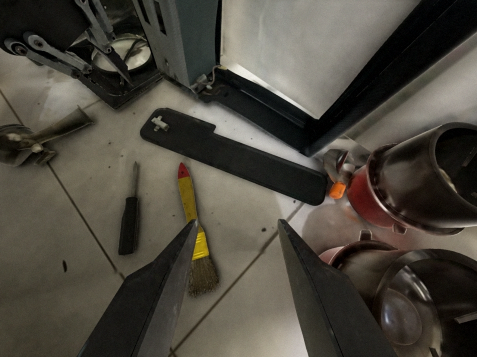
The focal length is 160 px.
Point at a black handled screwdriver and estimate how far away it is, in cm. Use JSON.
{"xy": [131, 212], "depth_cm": 22.6}
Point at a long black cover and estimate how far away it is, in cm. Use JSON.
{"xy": [212, 151], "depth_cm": 27.3}
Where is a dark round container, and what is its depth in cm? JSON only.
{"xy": [422, 177], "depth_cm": 16.2}
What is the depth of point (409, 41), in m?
0.16
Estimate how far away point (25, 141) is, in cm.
23.4
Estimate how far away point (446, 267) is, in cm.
14.4
